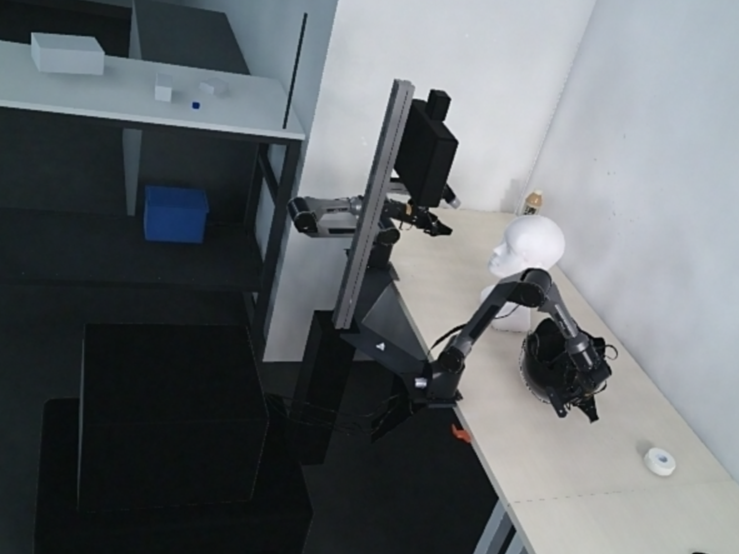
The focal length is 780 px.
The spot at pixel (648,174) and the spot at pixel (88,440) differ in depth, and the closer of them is the spot at pixel (88,440).
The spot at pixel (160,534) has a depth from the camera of 2.09 meters.
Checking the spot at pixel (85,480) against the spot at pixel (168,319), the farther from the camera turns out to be the spot at pixel (168,319).
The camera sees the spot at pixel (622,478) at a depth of 1.93 meters.
